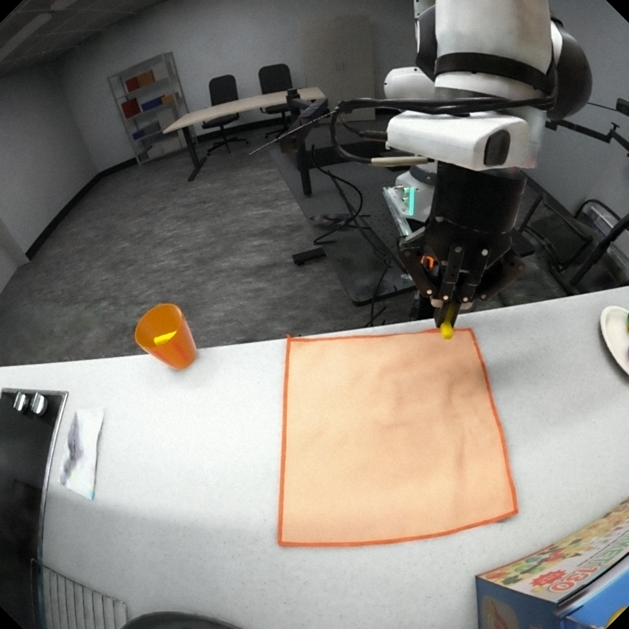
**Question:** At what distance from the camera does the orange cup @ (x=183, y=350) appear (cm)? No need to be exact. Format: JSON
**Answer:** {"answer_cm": 38}

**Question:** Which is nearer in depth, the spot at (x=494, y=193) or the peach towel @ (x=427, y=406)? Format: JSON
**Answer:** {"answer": "spot at (x=494, y=193)"}

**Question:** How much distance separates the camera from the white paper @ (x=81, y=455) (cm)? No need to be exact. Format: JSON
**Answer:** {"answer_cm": 32}

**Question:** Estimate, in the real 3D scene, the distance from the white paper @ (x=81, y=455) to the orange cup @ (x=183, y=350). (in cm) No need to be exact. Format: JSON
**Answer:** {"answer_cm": 25}

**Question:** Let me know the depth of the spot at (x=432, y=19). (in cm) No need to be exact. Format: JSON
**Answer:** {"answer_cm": 14}

